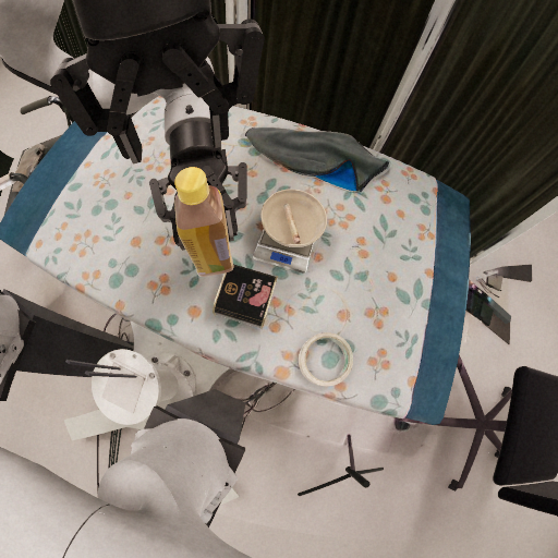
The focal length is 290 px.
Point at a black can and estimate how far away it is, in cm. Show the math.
Pixel: (239, 284)
Edge pixels: (237, 321), (251, 269)
Span in pixels = √((251 − 237)² + (321 − 269)²) = 54 px
True span ≈ 9.0 cm
Distance from the camera = focal length × true span ÷ span in pixels = 290 × 9.0 ÷ 54 = 48.3 cm
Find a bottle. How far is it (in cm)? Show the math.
Pixel: (196, 226)
Edge pixels: (178, 236), (226, 228)
Span in pixels = √((226 − 178)² + (236 − 228)²) = 49 px
True span ≈ 5.4 cm
Distance from the camera = focal length × true span ÷ span in pixels = 290 × 5.4 ÷ 49 = 32.0 cm
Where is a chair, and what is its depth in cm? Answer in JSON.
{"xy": [531, 419], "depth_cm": 69.1}
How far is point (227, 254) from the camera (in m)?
0.38
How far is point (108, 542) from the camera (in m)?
0.09
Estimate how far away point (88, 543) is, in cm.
8.4
